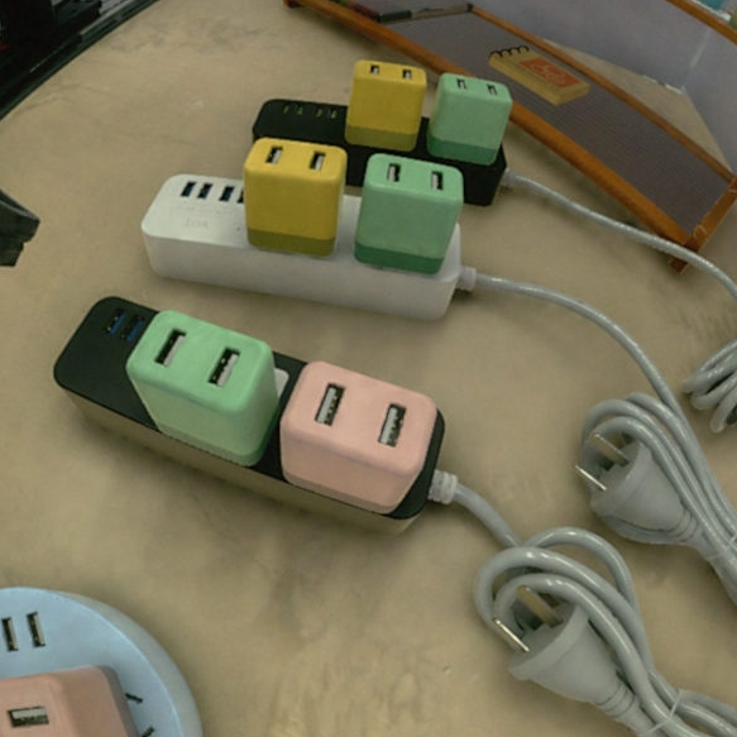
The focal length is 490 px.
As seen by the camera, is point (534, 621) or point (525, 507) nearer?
point (534, 621)

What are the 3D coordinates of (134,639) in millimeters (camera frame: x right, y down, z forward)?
(-79, 94, 139)

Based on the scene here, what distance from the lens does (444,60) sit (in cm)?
35.8

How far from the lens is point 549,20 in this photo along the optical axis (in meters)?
0.513

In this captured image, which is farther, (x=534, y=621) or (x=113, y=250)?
(x=113, y=250)

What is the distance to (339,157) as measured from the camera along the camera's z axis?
0.188 m

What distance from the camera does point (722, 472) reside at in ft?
0.740

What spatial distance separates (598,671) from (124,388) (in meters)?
0.205

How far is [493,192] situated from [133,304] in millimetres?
221

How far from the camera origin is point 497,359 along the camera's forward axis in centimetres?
24.3

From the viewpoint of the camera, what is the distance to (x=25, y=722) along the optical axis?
85 mm

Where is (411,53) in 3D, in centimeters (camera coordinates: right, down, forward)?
(3.9, -26.7, 35.9)

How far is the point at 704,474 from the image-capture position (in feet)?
0.596

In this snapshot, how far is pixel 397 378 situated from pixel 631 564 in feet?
0.474

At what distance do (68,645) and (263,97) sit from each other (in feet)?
1.219

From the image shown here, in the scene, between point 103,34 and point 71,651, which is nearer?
point 71,651

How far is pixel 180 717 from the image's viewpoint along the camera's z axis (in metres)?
0.126

